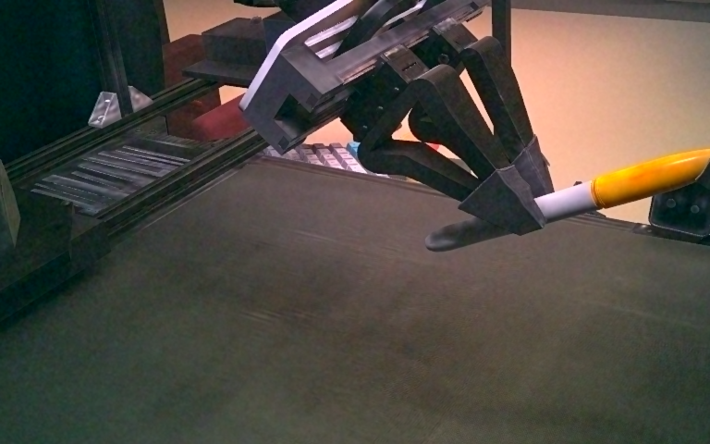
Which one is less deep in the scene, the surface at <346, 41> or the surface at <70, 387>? The surface at <346, 41>.
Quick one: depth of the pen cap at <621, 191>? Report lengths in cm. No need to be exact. Approximately 37 cm.
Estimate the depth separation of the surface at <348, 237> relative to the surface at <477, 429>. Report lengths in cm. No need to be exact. Approximately 22 cm.
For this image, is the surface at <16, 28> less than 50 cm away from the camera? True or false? False.
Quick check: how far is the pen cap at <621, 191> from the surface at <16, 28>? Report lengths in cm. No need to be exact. Approximately 73 cm.
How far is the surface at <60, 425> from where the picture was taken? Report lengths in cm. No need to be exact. Approximately 57 cm.
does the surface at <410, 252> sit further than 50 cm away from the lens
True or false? True.
